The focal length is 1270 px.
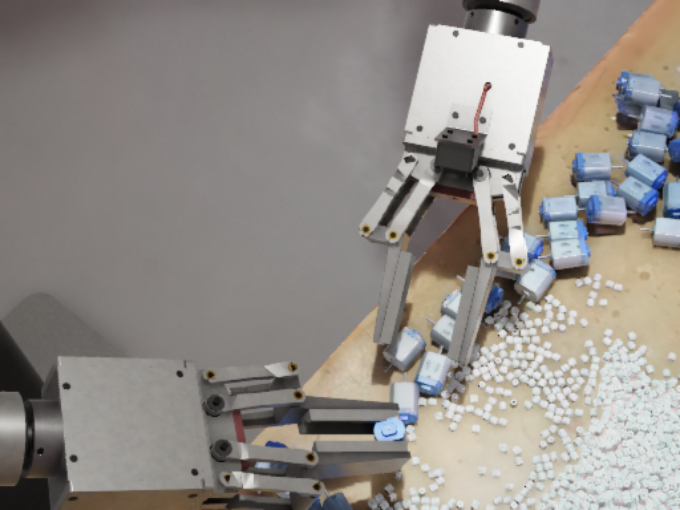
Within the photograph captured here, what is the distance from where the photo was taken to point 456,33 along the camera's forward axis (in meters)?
0.830

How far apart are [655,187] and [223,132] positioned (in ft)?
3.621

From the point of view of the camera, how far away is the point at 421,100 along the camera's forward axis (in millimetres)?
829

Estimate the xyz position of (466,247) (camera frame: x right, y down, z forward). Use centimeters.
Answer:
(9.1, -0.5, 91.5)

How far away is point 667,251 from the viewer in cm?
89.6

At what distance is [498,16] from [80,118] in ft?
4.098

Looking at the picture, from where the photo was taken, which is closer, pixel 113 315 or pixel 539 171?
pixel 539 171

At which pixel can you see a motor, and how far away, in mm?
[412,340], 864 mm

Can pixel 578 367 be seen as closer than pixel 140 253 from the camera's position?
Yes

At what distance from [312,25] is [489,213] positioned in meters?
1.252

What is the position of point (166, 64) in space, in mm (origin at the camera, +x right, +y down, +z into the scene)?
(-273, -300, 2004)

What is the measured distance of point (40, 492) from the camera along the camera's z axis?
4.864 ft

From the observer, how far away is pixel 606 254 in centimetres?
90.0

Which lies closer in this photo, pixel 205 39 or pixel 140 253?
pixel 140 253

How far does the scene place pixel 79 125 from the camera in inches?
77.16

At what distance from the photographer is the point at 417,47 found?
77.49 inches

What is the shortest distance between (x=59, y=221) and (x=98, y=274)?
0.117 metres

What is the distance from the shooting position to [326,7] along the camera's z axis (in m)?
2.030
